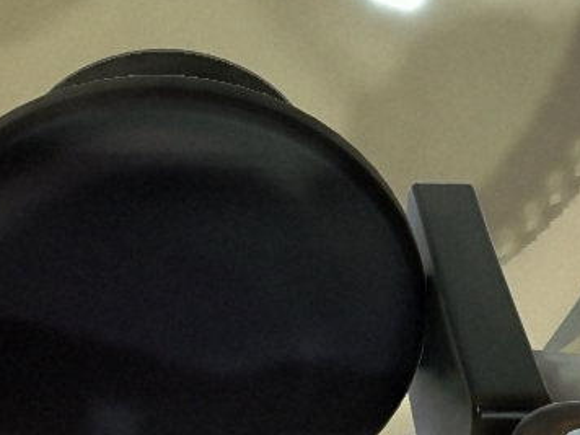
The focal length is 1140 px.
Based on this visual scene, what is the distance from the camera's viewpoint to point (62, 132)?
0.102 m

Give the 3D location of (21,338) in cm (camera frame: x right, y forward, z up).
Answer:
(-2.6, 11.2, -1.2)

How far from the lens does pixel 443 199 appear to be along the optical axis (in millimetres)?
123

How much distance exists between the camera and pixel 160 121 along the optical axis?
10.2 cm

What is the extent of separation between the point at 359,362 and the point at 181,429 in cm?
2.0

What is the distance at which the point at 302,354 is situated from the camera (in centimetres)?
11.5

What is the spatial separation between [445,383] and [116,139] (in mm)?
38

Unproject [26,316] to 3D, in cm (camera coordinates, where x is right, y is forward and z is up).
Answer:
(-2.6, 11.1, -1.0)

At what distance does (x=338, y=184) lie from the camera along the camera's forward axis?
106 millimetres

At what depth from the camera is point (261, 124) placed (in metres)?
0.103

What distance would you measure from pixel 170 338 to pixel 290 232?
0.65 inches

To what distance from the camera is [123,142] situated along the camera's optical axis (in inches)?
4.03

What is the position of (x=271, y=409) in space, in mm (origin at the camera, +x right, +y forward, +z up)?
(-2, 119, -20)

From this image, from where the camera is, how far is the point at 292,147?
0.341ft

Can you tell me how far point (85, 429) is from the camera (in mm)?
119

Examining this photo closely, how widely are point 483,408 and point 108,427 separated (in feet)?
0.135

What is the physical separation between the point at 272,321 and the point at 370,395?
1.5 cm
